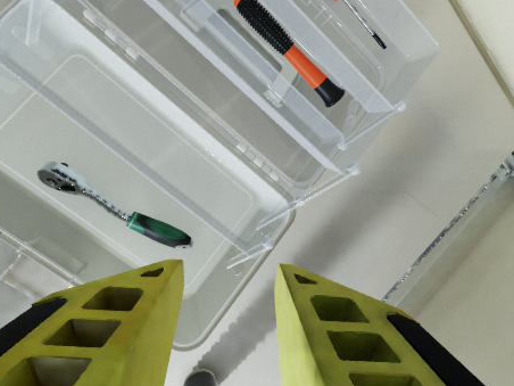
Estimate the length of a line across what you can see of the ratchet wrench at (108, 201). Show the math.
True size ≈ 15.1 cm
Opposite edges: (40, 166), (193, 245)
Size in the image = √((193 - 40)² + (245 - 166)²) = 172 px
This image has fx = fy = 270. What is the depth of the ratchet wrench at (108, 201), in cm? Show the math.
Depth = focal length × true size / size in the image = 270 × 15.1 / 172 = 23.7 cm
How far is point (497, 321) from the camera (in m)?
0.312
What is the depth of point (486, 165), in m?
0.384
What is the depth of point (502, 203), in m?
0.428
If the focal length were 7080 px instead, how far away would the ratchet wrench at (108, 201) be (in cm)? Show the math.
Depth = focal length × true size / size in the image = 7080 × 15.1 / 172 = 621.6 cm
